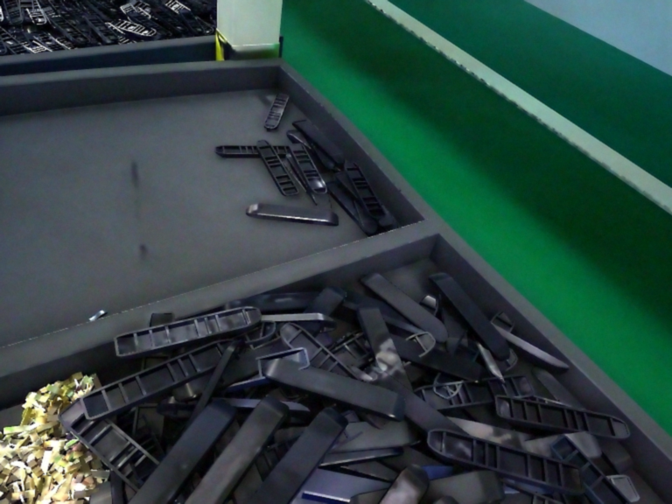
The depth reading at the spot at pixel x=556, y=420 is 22.0 cm.
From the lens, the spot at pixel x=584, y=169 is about 46.1 cm away.
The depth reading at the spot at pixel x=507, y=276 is 33.6 cm.
